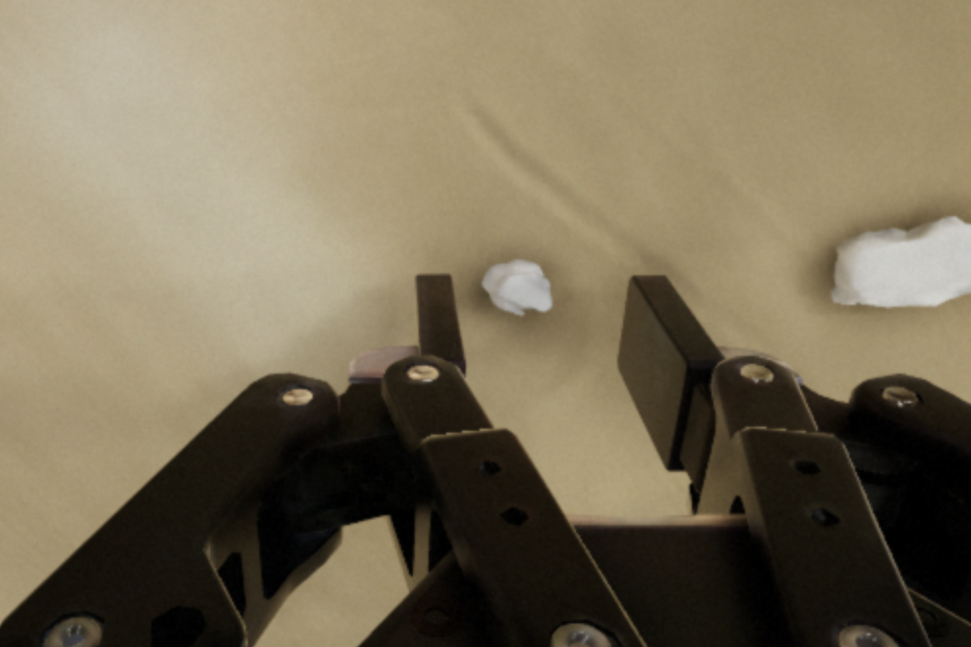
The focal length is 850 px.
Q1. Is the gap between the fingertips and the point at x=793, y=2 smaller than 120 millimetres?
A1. yes

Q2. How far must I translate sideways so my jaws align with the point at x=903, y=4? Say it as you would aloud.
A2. right: sixty-five millimetres

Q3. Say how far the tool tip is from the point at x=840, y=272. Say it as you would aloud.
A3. sixty-five millimetres

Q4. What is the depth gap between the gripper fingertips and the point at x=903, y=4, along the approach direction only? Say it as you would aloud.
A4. twelve millimetres

